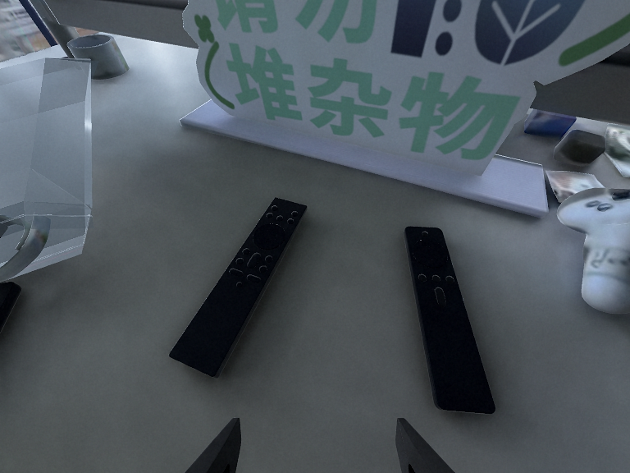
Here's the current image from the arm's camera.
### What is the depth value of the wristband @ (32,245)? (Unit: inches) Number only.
8.6

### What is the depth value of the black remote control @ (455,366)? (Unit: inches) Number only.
6.8

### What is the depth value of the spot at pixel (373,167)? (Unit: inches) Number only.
12.3

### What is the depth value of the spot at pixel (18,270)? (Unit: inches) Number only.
8.4

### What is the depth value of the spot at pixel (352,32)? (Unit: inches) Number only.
9.6

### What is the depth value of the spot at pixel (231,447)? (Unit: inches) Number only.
3.9

